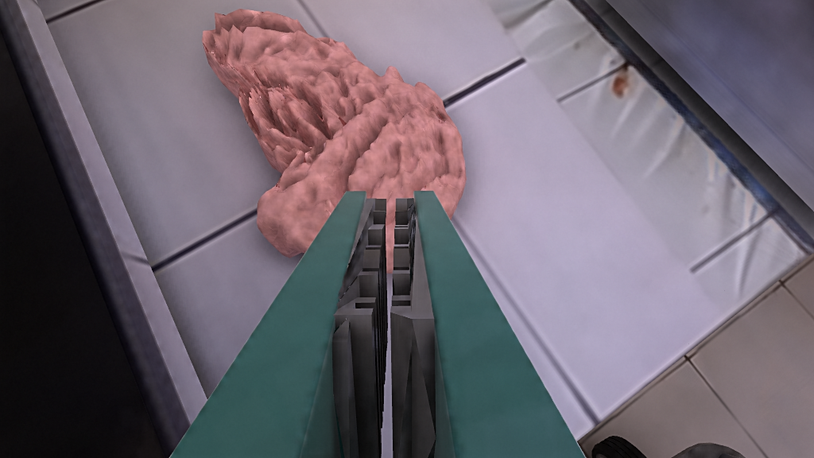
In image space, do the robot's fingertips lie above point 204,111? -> no
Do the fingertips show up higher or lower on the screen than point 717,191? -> lower
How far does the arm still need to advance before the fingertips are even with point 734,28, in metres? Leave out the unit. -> 0.099
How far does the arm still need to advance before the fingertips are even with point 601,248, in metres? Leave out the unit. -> 0.086
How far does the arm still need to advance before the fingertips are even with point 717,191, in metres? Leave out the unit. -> 0.103
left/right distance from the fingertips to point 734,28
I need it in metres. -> right by 0.137
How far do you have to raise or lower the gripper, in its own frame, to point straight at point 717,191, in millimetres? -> down by 17
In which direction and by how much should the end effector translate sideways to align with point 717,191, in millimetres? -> right by 153
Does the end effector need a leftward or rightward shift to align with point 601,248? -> right
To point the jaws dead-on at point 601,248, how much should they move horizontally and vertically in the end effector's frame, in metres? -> right by 0.093, then down by 0.039
